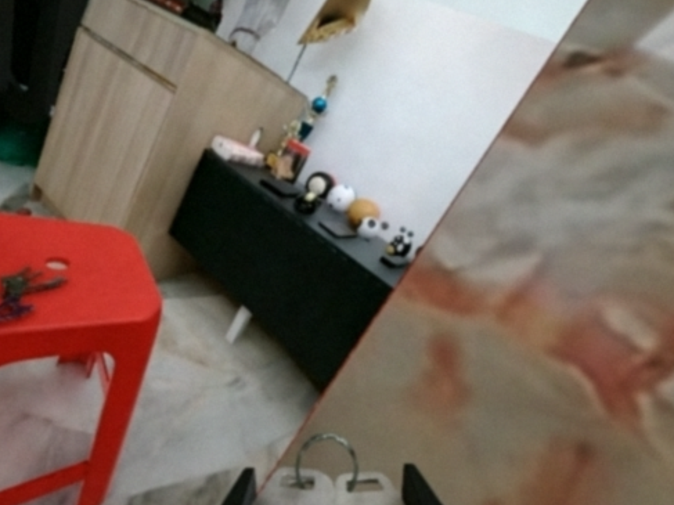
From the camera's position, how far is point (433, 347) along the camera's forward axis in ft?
0.66

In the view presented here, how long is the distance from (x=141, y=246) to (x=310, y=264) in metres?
0.63

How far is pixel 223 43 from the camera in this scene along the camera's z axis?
85.1cm

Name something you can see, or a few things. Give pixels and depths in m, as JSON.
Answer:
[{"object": "tan panel", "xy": [331, 21], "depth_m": 1.139}, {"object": "wooden cabinet door", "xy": [97, 148], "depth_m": 1.008}, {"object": "wooden cabinet drawer", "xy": [161, 39], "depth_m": 0.859}]

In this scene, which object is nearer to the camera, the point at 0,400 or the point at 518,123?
the point at 518,123

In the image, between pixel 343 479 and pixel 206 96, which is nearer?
pixel 343 479

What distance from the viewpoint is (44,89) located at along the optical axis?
142 mm

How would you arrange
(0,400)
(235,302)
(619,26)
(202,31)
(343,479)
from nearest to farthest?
(343,479) < (619,26) < (0,400) < (202,31) < (235,302)

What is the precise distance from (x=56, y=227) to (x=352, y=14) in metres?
1.17

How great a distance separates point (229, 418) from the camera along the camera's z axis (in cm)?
97.5

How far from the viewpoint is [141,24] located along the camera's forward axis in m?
0.88

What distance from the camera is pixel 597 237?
6.70 inches

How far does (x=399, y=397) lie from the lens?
20.9cm

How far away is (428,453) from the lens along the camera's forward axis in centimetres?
20.7

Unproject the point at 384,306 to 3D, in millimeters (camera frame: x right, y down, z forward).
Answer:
(27, 30, 208)

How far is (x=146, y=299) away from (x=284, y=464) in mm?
423

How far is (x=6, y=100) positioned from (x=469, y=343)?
273 mm

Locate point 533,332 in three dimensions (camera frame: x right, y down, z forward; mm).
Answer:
(103, 39, 184)
